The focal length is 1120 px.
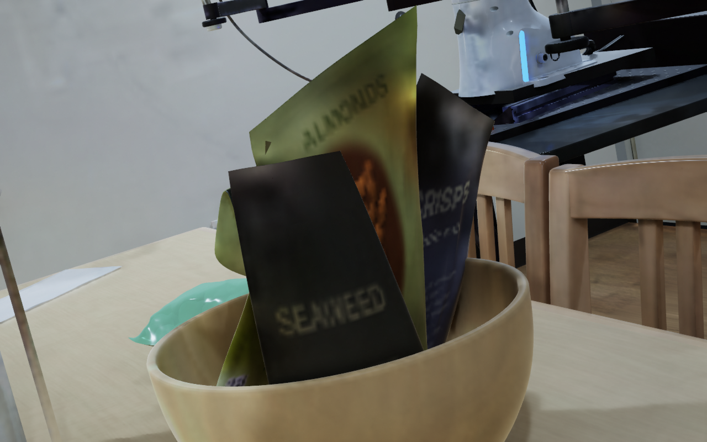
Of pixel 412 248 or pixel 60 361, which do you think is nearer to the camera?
pixel 412 248

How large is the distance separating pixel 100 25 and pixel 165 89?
263 millimetres

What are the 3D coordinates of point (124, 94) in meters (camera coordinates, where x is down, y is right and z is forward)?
(-0.361, -0.654, 3.199)

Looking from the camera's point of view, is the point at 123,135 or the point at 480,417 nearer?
the point at 480,417

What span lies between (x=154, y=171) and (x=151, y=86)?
246mm

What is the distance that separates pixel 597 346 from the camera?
0.965 meters

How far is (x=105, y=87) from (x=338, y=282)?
8.698 ft

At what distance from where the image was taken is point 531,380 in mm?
922

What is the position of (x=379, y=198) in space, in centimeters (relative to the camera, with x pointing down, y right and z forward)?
(-1.5, 1.7, 71.5)

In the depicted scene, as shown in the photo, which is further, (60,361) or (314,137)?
(60,361)

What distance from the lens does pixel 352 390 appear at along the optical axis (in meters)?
0.636

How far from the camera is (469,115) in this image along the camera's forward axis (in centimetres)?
79.5

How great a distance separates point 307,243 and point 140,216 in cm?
268.0

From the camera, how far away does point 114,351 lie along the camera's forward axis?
4.168ft

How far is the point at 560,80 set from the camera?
5.499 ft

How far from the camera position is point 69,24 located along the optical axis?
310.1cm

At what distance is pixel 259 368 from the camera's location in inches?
29.99
